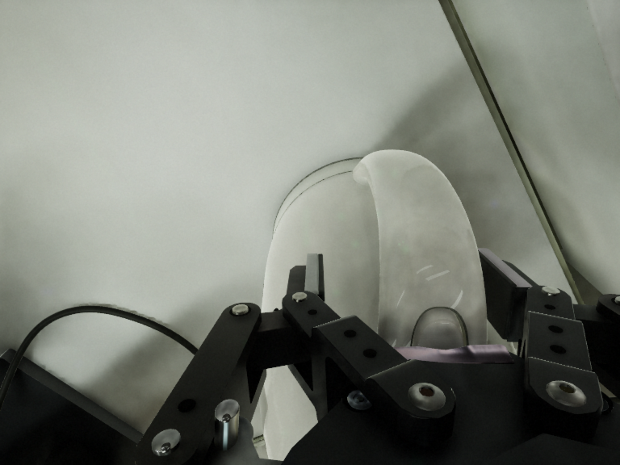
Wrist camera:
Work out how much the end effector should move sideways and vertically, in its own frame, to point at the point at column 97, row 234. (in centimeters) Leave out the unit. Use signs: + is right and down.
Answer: (-24.1, 5.0)
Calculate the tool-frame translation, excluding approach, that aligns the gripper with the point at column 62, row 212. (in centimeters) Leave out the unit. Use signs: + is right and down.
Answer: (-26.8, 2.8)
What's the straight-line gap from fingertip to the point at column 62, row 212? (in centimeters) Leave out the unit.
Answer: 32.0
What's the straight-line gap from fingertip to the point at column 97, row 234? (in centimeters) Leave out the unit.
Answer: 30.2
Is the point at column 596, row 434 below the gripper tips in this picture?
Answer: yes
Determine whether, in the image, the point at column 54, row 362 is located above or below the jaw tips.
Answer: below
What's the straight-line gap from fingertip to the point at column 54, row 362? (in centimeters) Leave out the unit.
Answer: 44.7
